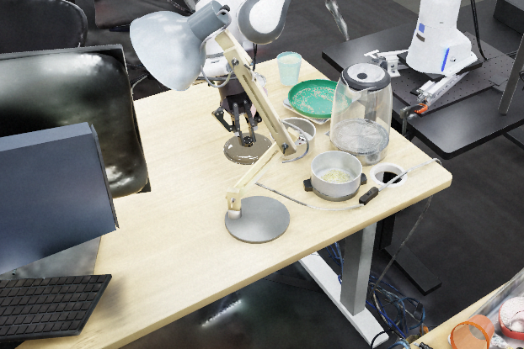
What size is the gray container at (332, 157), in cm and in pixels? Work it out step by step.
True size ≈ 13.1 cm
Edge pixels: (310, 165), (360, 186)
Apparent size = √((360 − 310)² + (186 − 165)²) = 54 px
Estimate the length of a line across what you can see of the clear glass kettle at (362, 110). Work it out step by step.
True size ≈ 14.6 cm
Edge pixels: (332, 107), (391, 113)
Apparent size = √((391 − 332)² + (113 − 107)²) = 59 px
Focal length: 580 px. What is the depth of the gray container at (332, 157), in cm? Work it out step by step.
Depth = focal length × true size / apparent size = 580 × 13.1 / 54 = 140.7 cm
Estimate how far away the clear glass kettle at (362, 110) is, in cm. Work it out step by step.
Depth = focal length × true size / apparent size = 580 × 14.6 / 59 = 143.5 cm
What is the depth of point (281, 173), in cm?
146.0
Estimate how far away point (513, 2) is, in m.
2.038
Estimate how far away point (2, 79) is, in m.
0.951
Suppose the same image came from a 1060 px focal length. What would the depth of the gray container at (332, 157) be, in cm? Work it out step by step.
Depth = focal length × true size / apparent size = 1060 × 13.1 / 54 = 257.1 cm
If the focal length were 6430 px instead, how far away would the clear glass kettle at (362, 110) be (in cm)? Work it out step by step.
Depth = focal length × true size / apparent size = 6430 × 14.6 / 59 = 1591.2 cm
